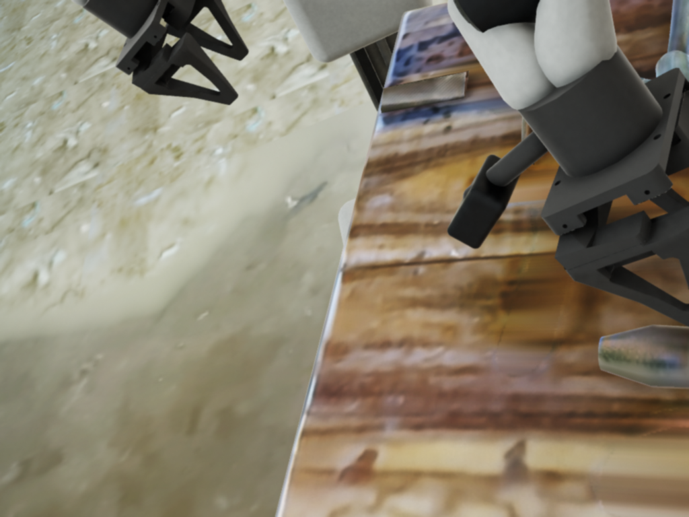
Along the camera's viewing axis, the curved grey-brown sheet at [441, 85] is 74.0 centimeters out.
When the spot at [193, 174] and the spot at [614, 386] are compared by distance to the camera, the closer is the spot at [614, 386].
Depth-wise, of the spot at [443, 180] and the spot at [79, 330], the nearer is the spot at [443, 180].
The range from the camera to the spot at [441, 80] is 74.4 centimeters.
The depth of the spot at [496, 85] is 38.5 centimeters.
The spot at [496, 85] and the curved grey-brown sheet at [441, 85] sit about 36.5 centimeters from each other.
